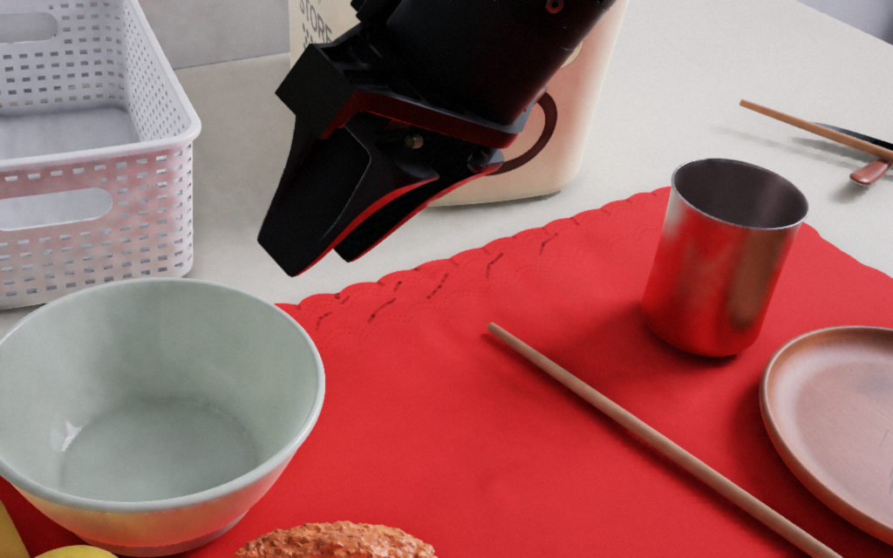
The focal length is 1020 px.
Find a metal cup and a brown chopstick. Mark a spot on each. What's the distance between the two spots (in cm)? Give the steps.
Metal cup: pixel (743, 234), depth ≈ 46.8 cm
Brown chopstick: pixel (609, 408), depth ≈ 46.9 cm
Gap in the image plane ≈ 10.1 cm
Depth gap = 46.9 − 46.8 = 0.1 cm
Straight-line distance = √(gap in the image plane² + depth gap²) = √(10.1² + 0.1²) = 10.1 cm
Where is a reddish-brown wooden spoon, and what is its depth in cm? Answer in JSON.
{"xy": [874, 168], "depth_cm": 70.0}
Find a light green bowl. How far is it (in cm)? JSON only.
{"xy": [121, 413], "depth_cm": 42.9}
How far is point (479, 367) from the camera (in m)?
0.49
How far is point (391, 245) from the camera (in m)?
0.58
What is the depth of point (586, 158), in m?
0.69
